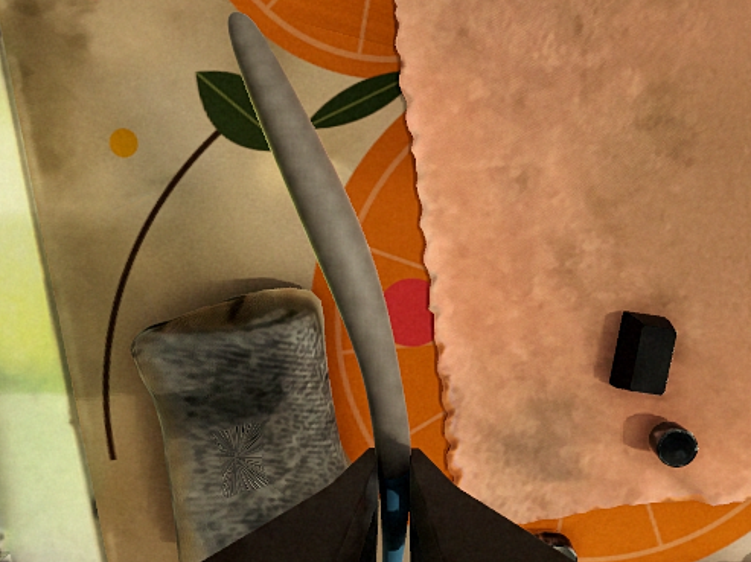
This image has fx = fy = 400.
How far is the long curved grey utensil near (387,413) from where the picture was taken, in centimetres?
9.4 cm
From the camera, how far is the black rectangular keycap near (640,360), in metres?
0.159 m
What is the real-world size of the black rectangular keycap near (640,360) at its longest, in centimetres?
3.1 cm
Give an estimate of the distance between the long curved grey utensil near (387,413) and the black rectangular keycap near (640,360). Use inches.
4.7 in
